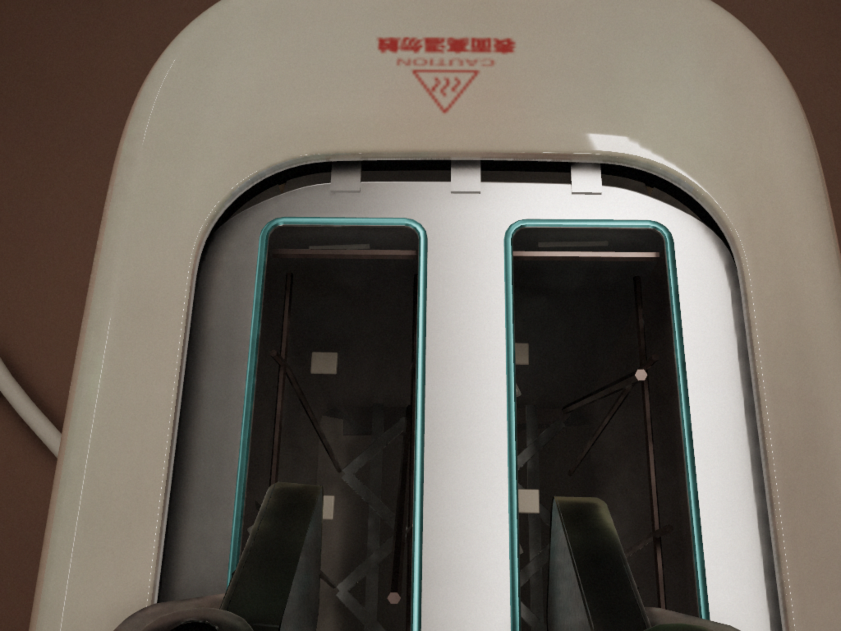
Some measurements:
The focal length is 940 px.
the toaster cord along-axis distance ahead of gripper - 6.5 inches
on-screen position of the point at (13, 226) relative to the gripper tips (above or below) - above
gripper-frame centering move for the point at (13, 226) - 5.8 inches to the left; 0.9 inches up
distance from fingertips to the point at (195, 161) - 3.1 inches
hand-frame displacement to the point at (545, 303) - 0.9 inches to the right; 0.9 inches up; 2.7 inches forward
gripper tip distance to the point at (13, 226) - 10.2 inches
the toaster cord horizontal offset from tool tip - 5.3 inches to the left
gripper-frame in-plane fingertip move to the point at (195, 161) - 1.7 inches to the left; 2.2 inches up
